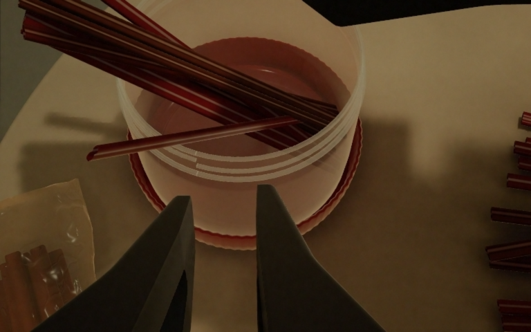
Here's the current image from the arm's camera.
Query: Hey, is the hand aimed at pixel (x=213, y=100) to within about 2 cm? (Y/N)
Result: N.
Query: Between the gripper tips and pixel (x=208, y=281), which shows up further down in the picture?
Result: Pixel (x=208, y=281).
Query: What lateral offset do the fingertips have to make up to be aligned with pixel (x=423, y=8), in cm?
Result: 4.0 cm to the right.
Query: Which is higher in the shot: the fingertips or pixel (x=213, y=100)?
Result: Pixel (x=213, y=100).
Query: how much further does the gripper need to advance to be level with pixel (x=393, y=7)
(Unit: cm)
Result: 2.9 cm.
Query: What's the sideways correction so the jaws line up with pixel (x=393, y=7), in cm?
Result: 3.4 cm to the right.
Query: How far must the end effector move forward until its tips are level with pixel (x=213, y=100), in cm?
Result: 9.5 cm.
